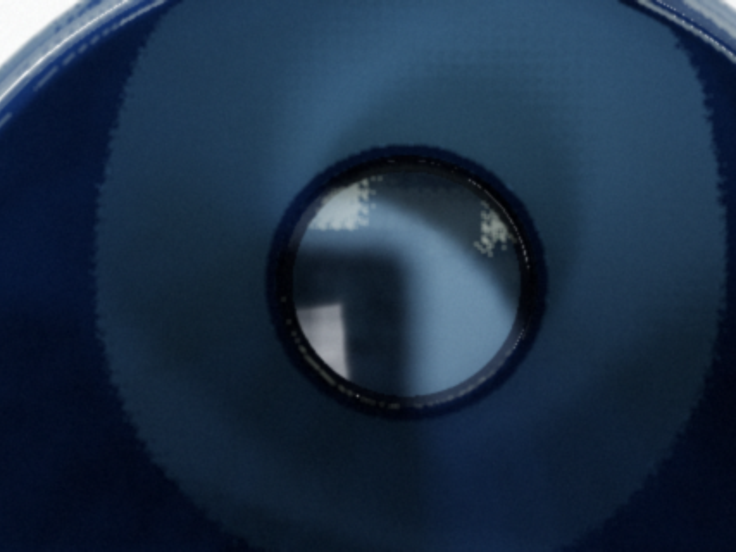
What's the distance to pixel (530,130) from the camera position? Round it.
Approximately 5 in.
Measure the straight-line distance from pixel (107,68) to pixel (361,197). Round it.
Approximately 4 in.
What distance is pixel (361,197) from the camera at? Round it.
Approximately 6 in.
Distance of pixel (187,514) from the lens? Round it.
Approximately 5 in.
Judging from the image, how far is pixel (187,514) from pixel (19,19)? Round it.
Approximately 5 in.
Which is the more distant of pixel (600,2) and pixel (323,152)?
Pixel (323,152).
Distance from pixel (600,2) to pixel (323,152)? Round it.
Approximately 3 in.
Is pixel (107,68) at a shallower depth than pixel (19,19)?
Yep.
